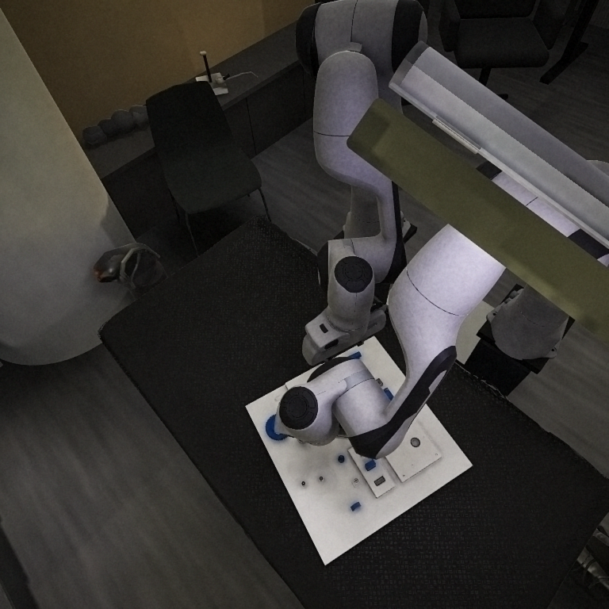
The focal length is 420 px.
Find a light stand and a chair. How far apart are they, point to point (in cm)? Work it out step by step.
Light stand: at (453, 201), depth ~ 32.8 cm
Chair: at (208, 150), depth ~ 213.5 cm
Gap across the image ~ 93.5 cm
Depth gap = 213.5 - 32.8 = 180.7 cm
Distance = sqrt(gap across the image**2 + depth gap**2) = sqrt(93.5**2 + 180.7**2) = 203.5 cm
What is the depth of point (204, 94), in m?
1.964
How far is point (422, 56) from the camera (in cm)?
30.5
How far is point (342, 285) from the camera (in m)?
0.736
